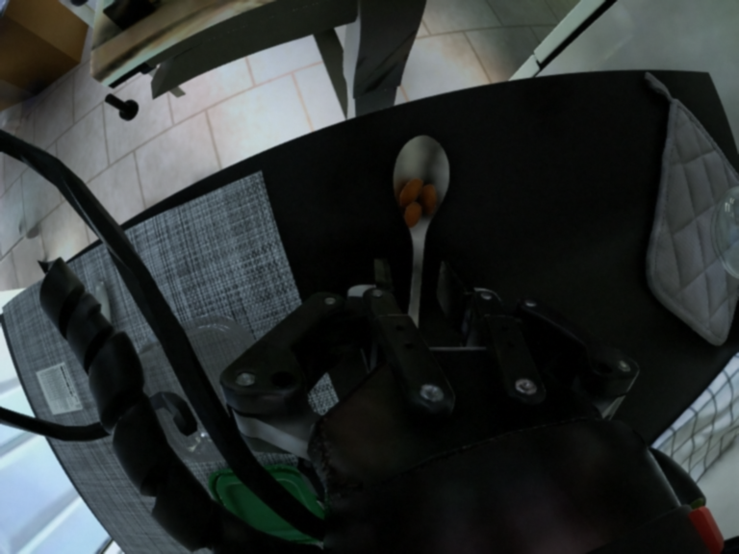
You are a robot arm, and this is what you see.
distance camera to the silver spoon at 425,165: 188 mm
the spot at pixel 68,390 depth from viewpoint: 194 mm
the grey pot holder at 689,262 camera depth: 197 mm
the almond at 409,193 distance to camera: 184 mm
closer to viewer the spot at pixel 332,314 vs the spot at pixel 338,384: the spot at pixel 332,314
